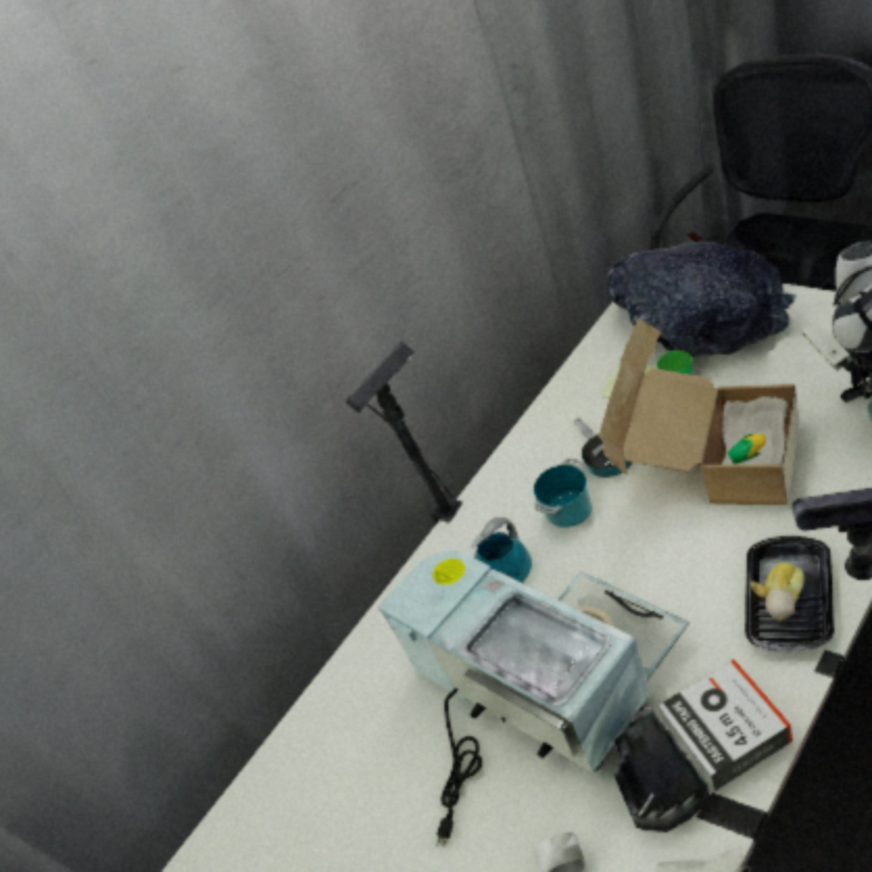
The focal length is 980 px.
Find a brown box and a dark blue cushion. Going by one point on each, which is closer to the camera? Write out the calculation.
Brown box: at (649, 434), depth ≈ 197.9 cm
Dark blue cushion: at (729, 288), depth ≈ 217.9 cm
Compare the depths: 197.9 < 217.9
Answer: brown box
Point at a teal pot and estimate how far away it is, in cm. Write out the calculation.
Pixel: (560, 493)
Edge pixels: (563, 463), (563, 527)
Apparent span = 527 - 463 = 64 px
Real span ≈ 13.7 cm
Depth = focal length × real span / apparent span = 980 × 13.7 / 64 = 209.8 cm
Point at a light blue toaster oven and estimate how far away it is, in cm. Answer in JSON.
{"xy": [597, 718], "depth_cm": 159.3}
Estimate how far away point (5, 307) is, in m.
1.499
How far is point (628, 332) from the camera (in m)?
2.422
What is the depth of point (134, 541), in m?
1.827
